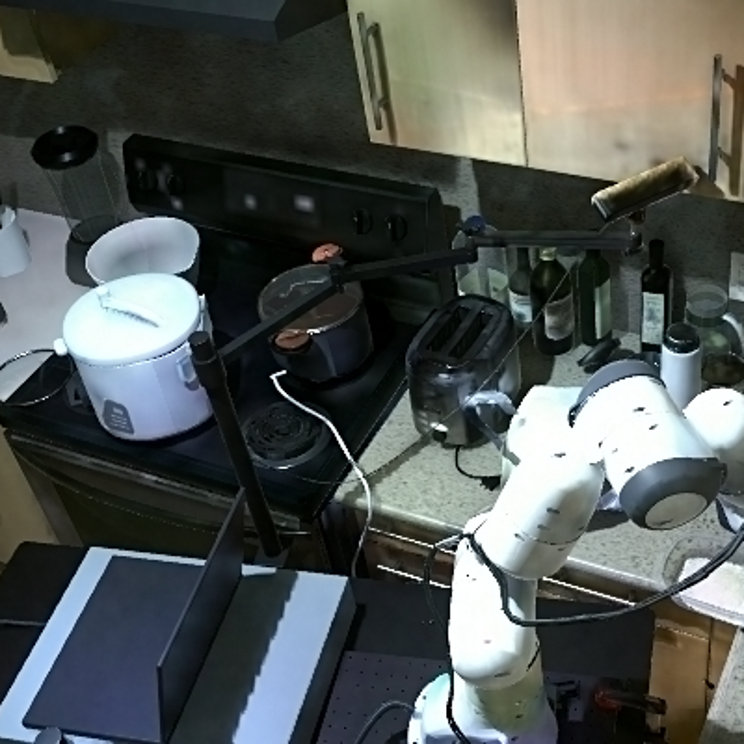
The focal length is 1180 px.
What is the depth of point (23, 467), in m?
2.513
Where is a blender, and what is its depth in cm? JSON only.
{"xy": [82, 205], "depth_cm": 267.1}
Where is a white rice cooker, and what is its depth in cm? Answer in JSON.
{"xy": [105, 341], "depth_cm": 215.5}
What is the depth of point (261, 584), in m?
1.985
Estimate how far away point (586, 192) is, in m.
2.317
